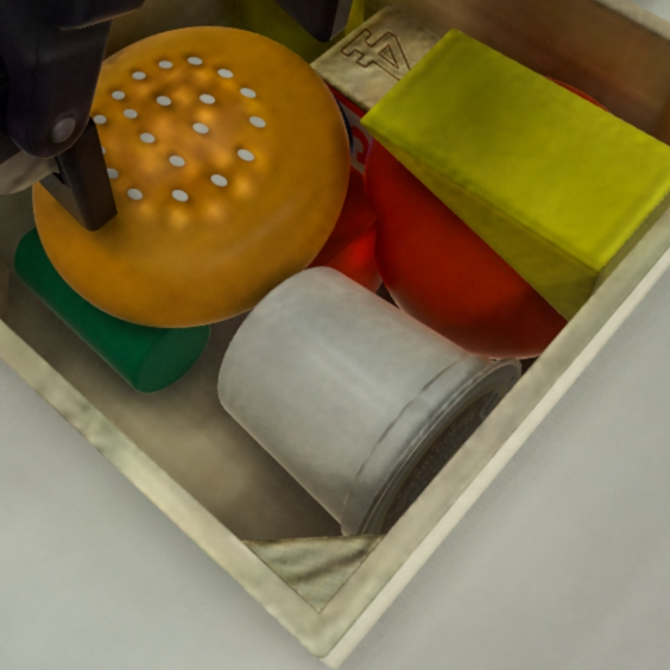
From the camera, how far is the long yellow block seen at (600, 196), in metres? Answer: 0.135 m
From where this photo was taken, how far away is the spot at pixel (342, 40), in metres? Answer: 0.189 m
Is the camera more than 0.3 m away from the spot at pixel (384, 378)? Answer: nope
